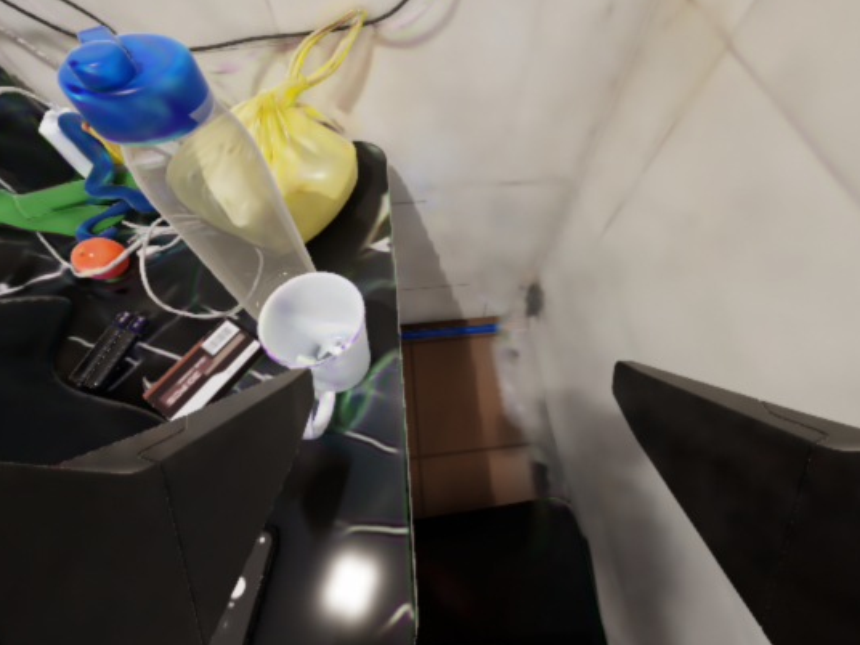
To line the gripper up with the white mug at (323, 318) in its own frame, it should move 0.114 m to the left and 0.061 m down.
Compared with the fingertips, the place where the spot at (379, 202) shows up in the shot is higher.
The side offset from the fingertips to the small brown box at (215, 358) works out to 0.218 m to the left.
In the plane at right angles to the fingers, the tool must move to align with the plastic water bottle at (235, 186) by 0.135 m to the left and 0.058 m up.
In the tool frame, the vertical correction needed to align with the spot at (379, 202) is 0.044 m up.
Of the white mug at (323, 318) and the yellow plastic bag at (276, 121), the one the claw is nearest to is the white mug.
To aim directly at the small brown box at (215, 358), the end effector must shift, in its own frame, down.
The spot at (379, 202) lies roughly 0.408 m from the fingertips.
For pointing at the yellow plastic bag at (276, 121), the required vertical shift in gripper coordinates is up.
